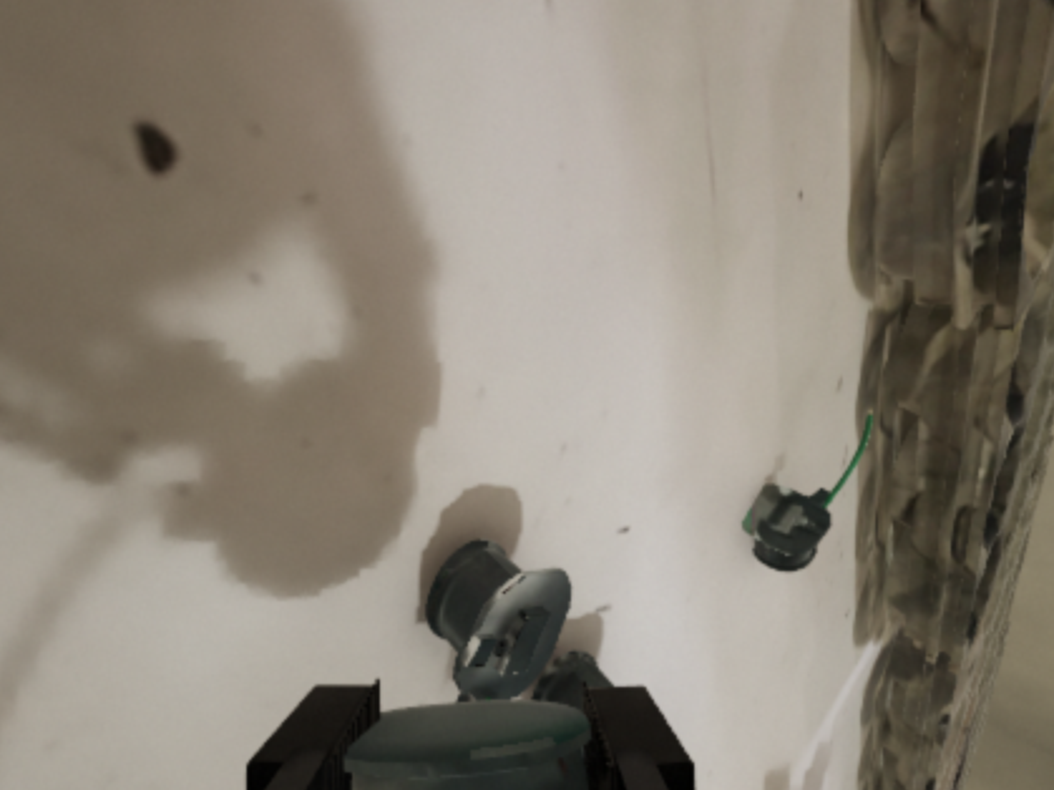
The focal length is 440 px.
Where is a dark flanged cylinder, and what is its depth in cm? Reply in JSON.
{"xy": [489, 617], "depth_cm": 10.3}
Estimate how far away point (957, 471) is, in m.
0.332
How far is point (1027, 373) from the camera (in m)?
0.348
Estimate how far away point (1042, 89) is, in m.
0.189
